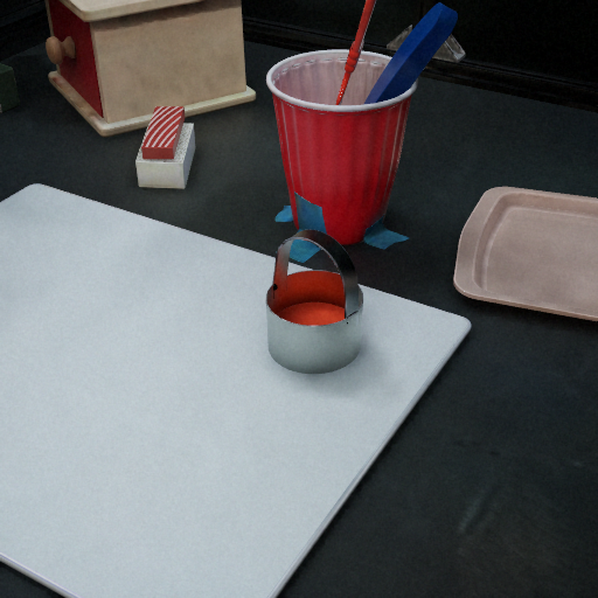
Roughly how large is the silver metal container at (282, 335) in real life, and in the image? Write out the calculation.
Physical size ≈ 8.1 cm
Opposite edges: (314, 230), (314, 373)
Size in pixels = 373 − 230 = 143 px
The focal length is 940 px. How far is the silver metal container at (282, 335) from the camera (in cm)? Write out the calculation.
Depth = focal length × physical size ÷ size in pixels = 940 × 8.1 ÷ 143 = 53.2 cm
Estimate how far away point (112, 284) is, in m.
0.61
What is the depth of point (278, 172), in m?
0.74
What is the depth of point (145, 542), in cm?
43.3
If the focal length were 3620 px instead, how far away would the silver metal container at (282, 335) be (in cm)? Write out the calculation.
Depth = focal length × physical size ÷ size in pixels = 3620 × 8.1 ÷ 143 = 205.0 cm
